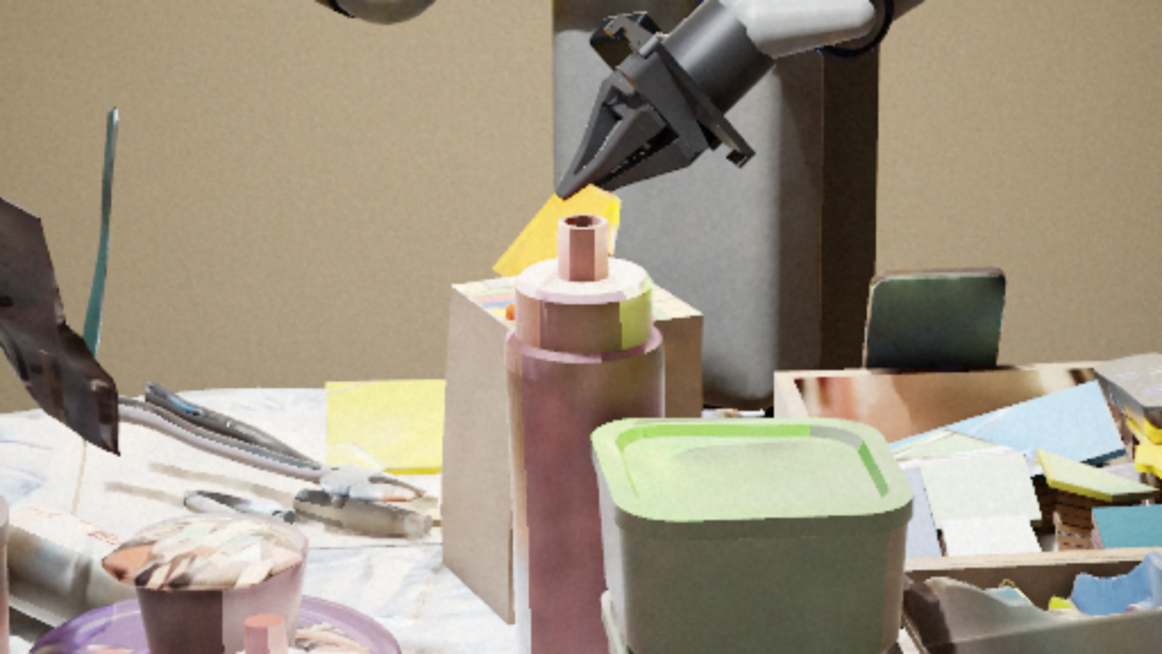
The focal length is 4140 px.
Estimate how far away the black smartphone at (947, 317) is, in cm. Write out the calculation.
Actual span ≈ 7.7 cm
Opposite edges: (867, 320), (1002, 315)
Span in the image = √((1002 − 867)² + (320 − 315)²) = 135 px
Depth = focal length × actual span / span in the image = 4140 × 7.7 / 135 = 236.1 cm
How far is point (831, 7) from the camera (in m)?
2.427
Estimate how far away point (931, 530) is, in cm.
215.2
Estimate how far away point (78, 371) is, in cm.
200.8
